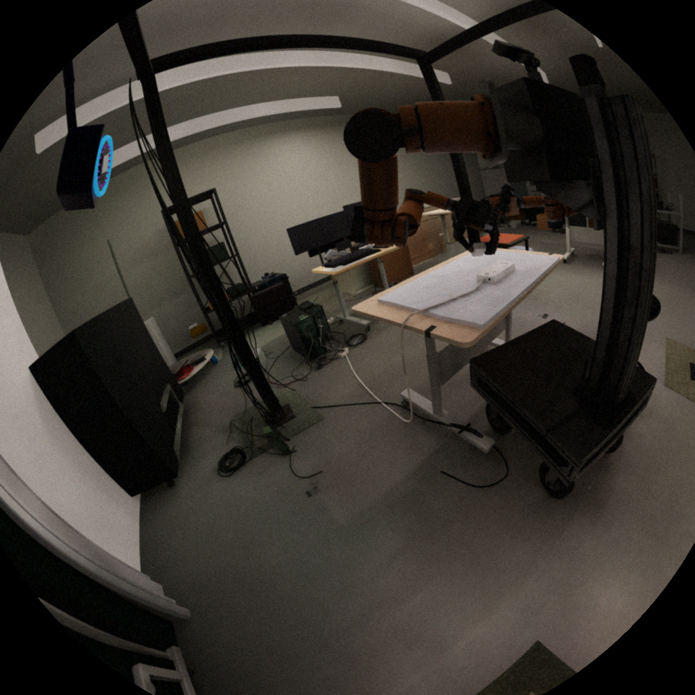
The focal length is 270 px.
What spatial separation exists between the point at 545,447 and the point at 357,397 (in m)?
1.156

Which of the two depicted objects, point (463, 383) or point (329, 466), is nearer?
point (329, 466)

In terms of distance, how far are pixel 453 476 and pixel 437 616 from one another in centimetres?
57.9

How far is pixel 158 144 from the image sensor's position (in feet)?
2.823

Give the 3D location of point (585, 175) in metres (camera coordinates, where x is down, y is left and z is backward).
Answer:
(-0.455, -0.630, -0.426)

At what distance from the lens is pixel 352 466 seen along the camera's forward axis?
1.225 meters

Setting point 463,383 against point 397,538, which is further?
point 463,383

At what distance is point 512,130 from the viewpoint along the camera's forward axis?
387 mm

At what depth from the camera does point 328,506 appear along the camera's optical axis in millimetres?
1058

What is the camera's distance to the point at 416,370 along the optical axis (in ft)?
5.660

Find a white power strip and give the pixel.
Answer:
(496, 272)

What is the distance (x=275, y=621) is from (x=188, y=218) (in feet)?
5.807

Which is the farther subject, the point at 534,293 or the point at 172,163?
the point at 534,293

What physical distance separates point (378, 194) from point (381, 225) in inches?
4.02

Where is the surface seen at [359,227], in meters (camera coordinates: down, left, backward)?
(-0.352, -0.036, -0.751)

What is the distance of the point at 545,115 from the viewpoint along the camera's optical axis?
348mm

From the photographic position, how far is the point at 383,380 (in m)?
1.738

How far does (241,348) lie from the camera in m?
1.424
